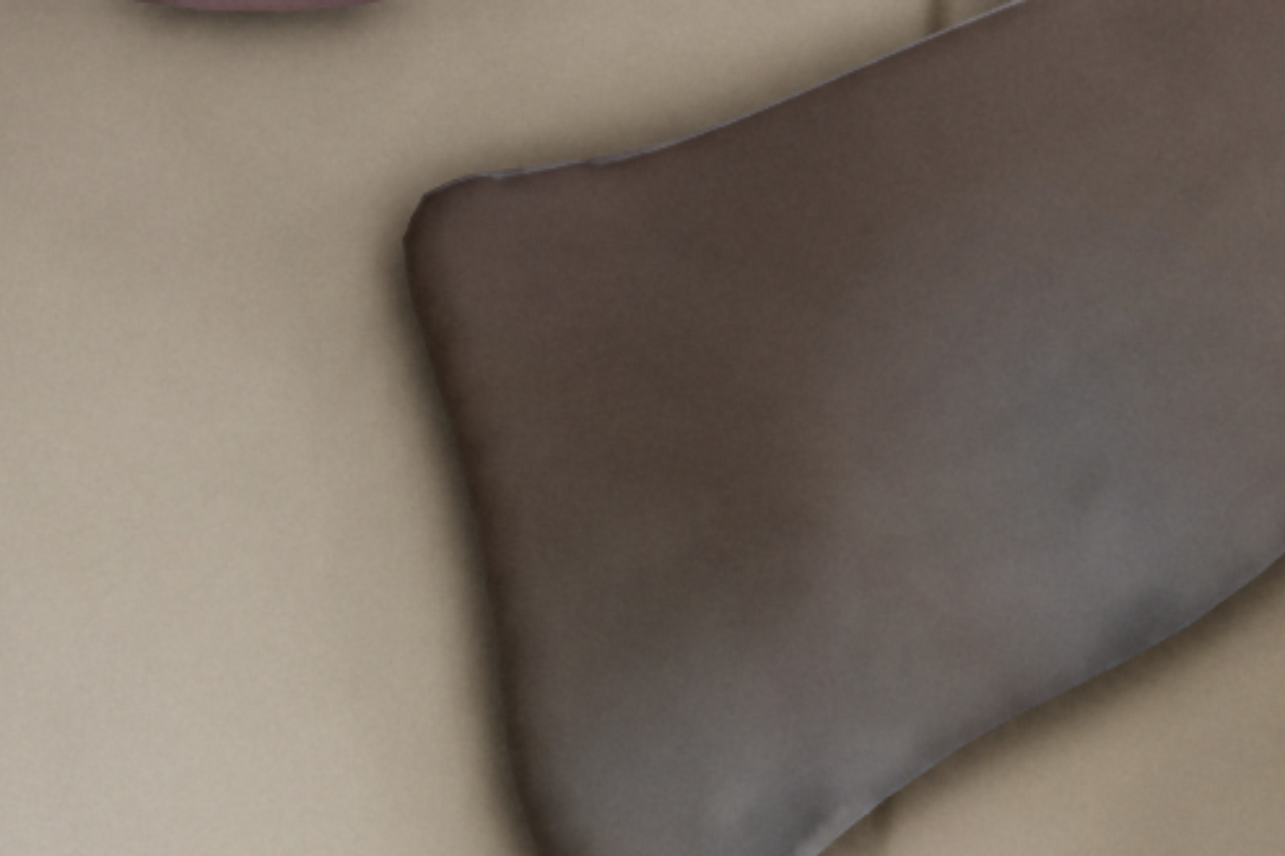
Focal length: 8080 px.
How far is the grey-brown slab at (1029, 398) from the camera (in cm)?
123.2
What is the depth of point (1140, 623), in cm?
118.5
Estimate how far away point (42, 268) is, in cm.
121.3
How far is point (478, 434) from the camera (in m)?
1.195
